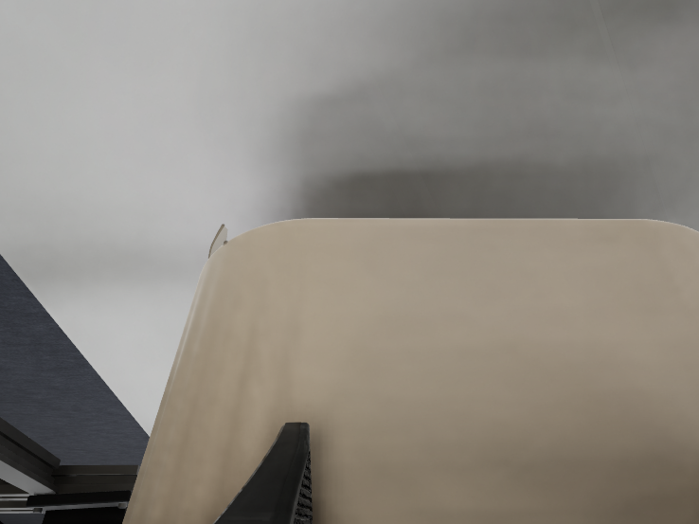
Looking through the camera, pixel x=471, y=157 is about 0.252m away.
Looking through the camera, pixel x=370, y=370 is about 0.143m away.
Looking through the camera, pixel x=368, y=200 is about 0.275m away.
Looking through the camera, pixel x=497, y=14 is about 0.195m away.
Looking through the camera, pixel x=594, y=116 is about 0.234m away.
